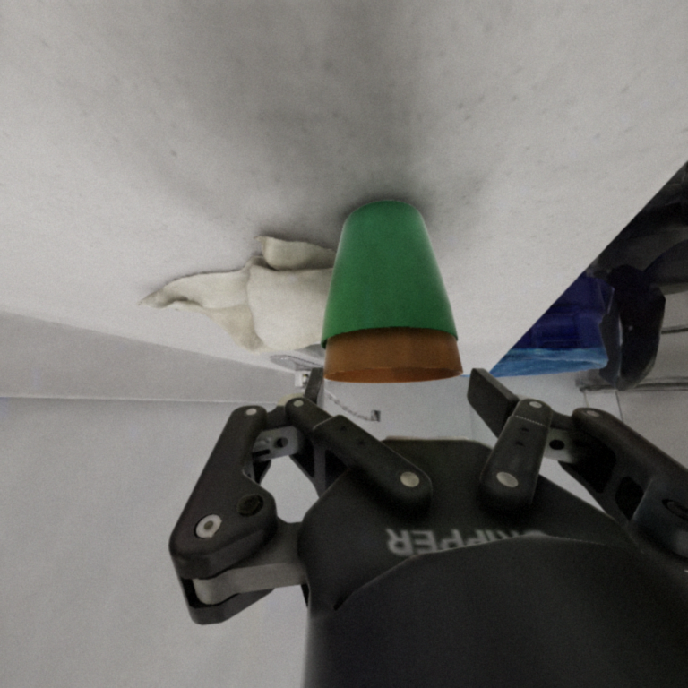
Give the depth of the faucet base plate located at (x=294, y=362) relative to the camera. (in m)
Answer:
about 0.626 metres
Where along the depth axis is the off-white towel located at (x=284, y=312), counting from the camera? (in m)
Answer:
about 0.225 metres
Find the distance between the point at (x=569, y=155) and the camera. (in m)
Answer:
about 0.126 metres
So how far away from us is the green cup located at (x=395, y=263) in this picture? (in m)
Answer:
about 0.131 metres
Let me know whether the point at (x=661, y=388) is farther from the camera than 3 metres. (yes/no)
Answer:
no
Which lies at a shorter distance from the camera: the point at (x=65, y=297) or the point at (x=522, y=63)?
Answer:
the point at (x=522, y=63)
What depth does the camera see the point at (x=337, y=31) at? (in m)
Answer:
about 0.085 metres
